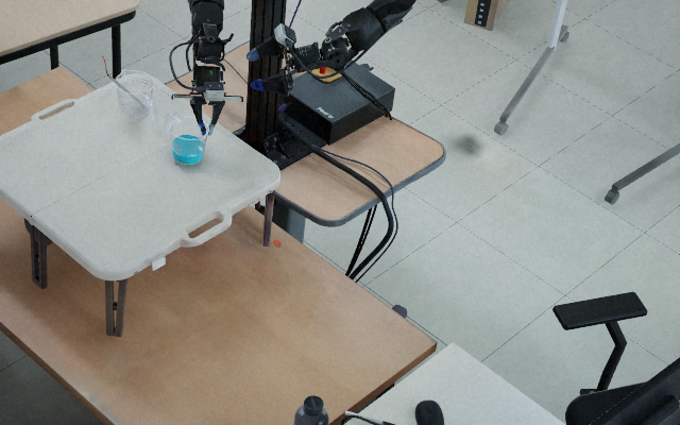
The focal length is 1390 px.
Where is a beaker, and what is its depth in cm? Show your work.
Pixel: (193, 143)
Endpoints: (178, 162), (188, 115)
Size in pixels = √((188 − 178)² + (162 − 115)²) = 48 px
True size ≈ 11.3 cm
Distance from the camera = focal length × true size ÷ size in pixels = 1390 × 11.3 ÷ 48 = 327.2 cm
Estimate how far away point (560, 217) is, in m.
4.736
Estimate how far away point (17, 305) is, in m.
3.182
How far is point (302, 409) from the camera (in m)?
2.761
